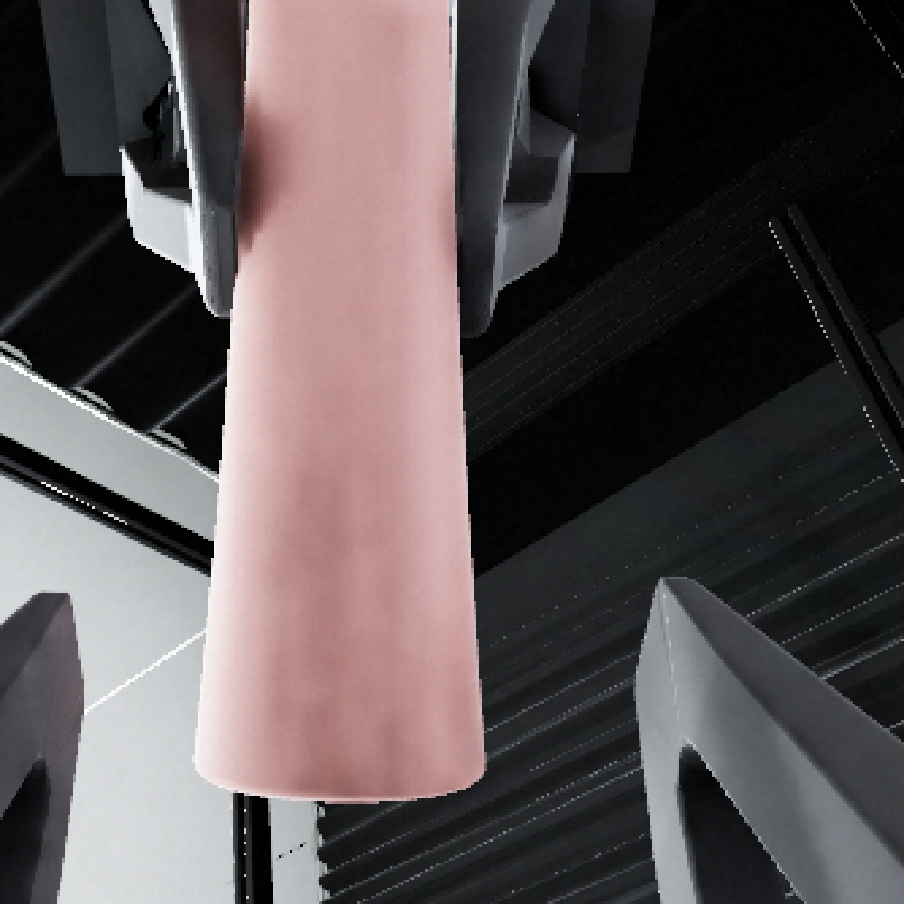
the point at (253, 412) left or right of hand	left
the point at (253, 412) forward distance from tips along the gripper's pointing direction	0.8 inches
sideways alignment to the point at (445, 545)	right: 0.3 inches
